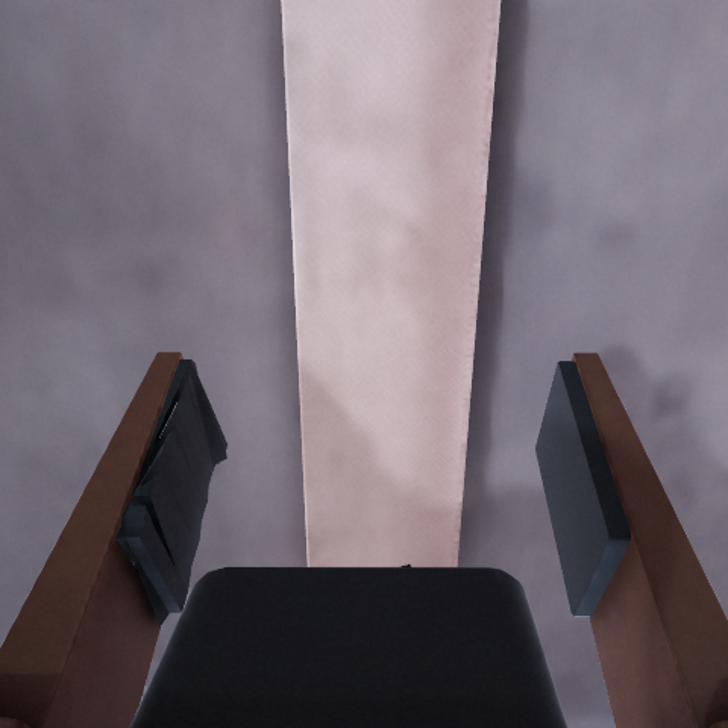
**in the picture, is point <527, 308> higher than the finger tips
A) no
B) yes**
B

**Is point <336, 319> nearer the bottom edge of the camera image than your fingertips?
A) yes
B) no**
B

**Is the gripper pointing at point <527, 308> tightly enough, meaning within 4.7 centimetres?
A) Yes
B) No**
A

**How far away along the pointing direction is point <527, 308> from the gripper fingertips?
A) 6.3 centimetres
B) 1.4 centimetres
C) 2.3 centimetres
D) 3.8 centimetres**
D

